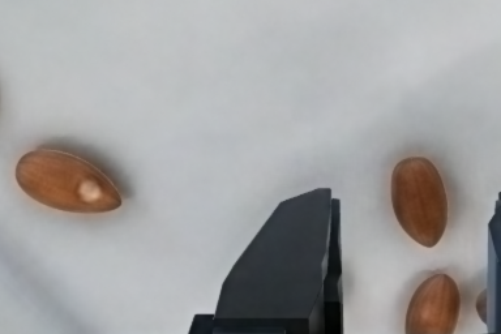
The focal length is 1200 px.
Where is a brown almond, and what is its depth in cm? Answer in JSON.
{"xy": [415, 218], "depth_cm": 23.8}
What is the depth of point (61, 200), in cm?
23.8
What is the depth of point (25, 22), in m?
0.233
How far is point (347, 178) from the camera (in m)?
0.243
